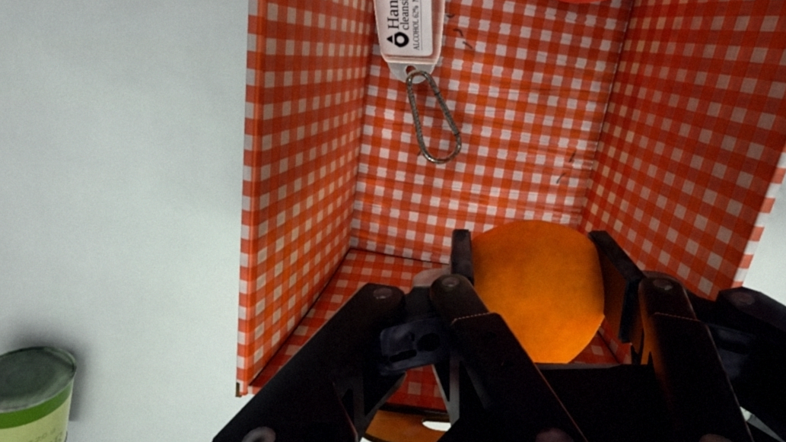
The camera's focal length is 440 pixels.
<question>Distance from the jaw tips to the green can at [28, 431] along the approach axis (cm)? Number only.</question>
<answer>4.0</answer>
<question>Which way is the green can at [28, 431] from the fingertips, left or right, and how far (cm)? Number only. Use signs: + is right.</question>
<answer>-26.7</answer>
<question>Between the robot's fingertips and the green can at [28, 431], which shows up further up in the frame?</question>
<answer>the robot's fingertips</answer>
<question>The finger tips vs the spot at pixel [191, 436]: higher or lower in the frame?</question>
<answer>higher</answer>
